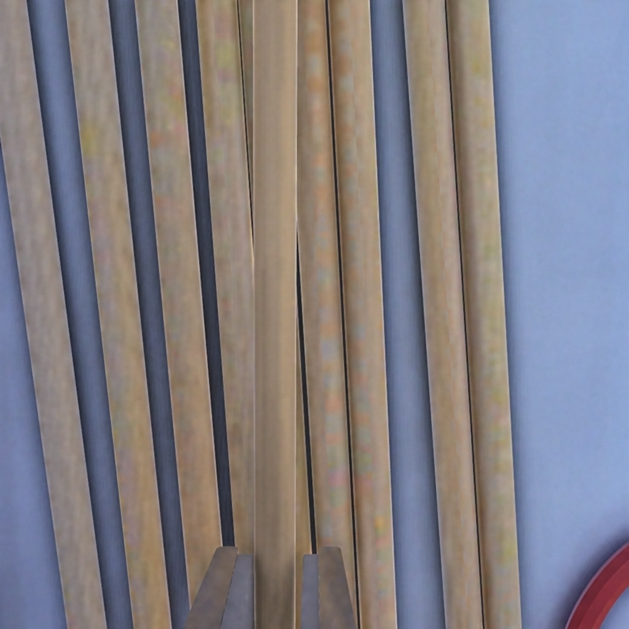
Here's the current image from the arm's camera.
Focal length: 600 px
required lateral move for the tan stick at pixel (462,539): right
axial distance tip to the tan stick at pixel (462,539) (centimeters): 3
